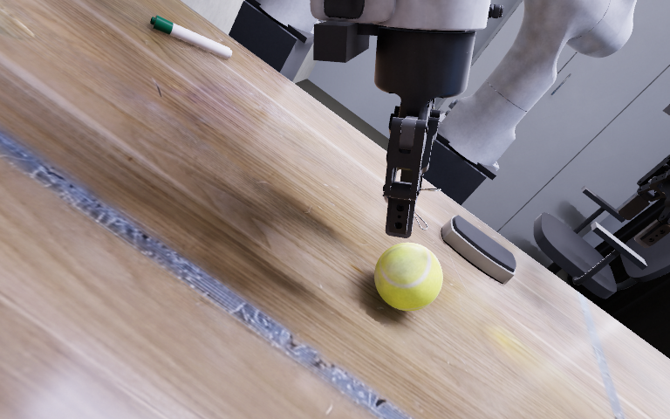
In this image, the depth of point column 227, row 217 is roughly 0.41m.
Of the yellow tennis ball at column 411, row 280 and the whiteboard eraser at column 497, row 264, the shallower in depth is the yellow tennis ball.
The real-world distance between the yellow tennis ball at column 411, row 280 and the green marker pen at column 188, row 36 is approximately 0.47m.
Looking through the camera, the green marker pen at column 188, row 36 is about 0.63m away.
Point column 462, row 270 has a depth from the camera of 0.58m.
